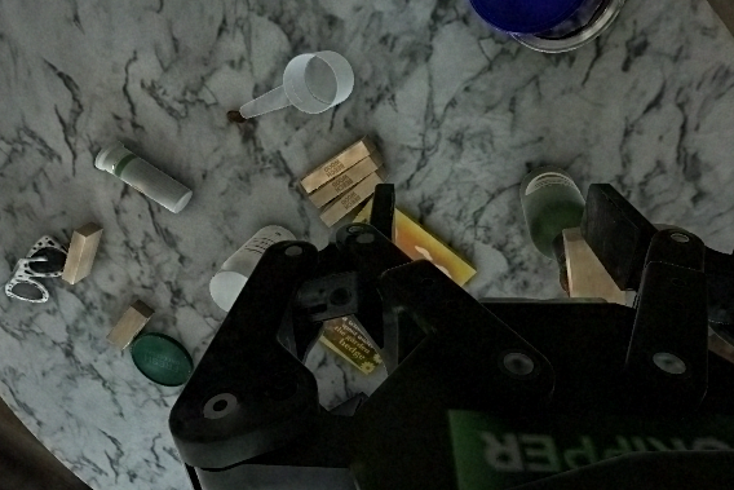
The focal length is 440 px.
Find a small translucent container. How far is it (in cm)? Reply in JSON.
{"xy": [305, 79], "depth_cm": 40.2}
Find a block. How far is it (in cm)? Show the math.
Location: (339, 204)
Edges: (323, 220), (386, 169)
Apparent size = √((386 − 323)² + (220 − 169)²) = 81 px
Physical size ≈ 7.9 cm
Depth = focal length × physical size ÷ apparent size = 440 × 7.9 ÷ 81 = 42.9 cm
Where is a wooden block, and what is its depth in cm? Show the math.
Location: (312, 177)
Edges: (303, 187), (372, 142)
Apparent size = √((372 − 303)² + (187 − 142)²) = 82 px
Physical size ≈ 7.8 cm
Depth = focal length × physical size ÷ apparent size = 440 × 7.8 ÷ 82 = 41.9 cm
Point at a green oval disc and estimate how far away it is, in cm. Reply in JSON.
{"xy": [153, 362], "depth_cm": 57.7}
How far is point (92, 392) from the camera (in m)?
0.630
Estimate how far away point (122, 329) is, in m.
0.547
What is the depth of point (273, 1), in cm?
38.2
